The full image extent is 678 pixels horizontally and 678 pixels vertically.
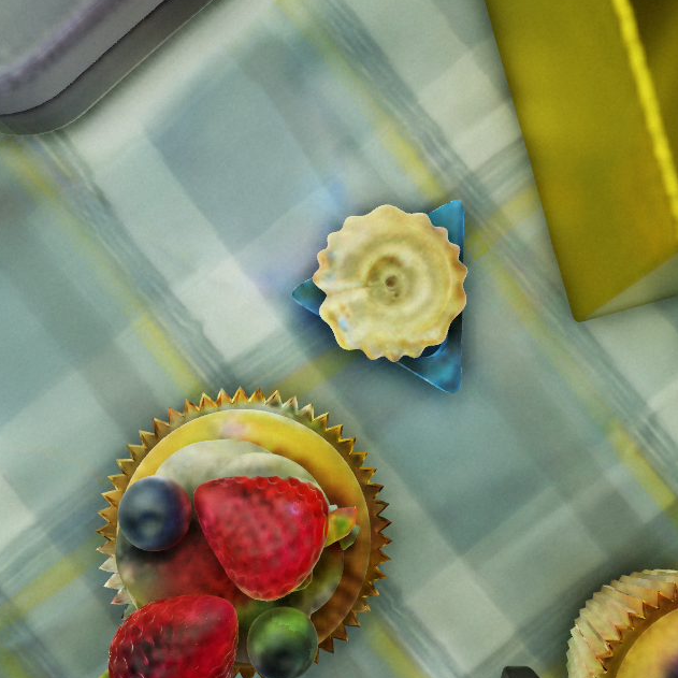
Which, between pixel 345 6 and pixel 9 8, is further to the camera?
pixel 345 6

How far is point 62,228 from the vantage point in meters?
0.18

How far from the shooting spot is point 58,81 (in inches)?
6.21

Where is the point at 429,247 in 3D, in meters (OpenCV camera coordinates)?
(0.023, -0.024, 0.172)

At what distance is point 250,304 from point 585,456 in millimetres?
104

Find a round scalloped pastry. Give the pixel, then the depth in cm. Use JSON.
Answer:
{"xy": [389, 248], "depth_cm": 17.1}

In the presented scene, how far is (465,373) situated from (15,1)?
0.477ft

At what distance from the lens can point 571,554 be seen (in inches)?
7.42

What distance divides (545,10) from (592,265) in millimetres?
66

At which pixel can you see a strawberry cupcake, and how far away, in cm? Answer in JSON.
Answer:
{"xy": [277, 527], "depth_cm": 11.9}

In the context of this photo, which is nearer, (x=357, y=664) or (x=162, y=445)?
(x=162, y=445)

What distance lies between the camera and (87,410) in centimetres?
18.0

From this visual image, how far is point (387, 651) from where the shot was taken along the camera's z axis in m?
0.18

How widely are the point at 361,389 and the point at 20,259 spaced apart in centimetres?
10.4

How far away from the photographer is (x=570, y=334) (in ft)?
0.62

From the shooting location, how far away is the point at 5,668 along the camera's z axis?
0.18 metres

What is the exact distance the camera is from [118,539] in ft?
0.42

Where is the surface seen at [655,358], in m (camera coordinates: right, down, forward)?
(0.090, 0.006, 0.192)

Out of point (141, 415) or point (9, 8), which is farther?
point (141, 415)
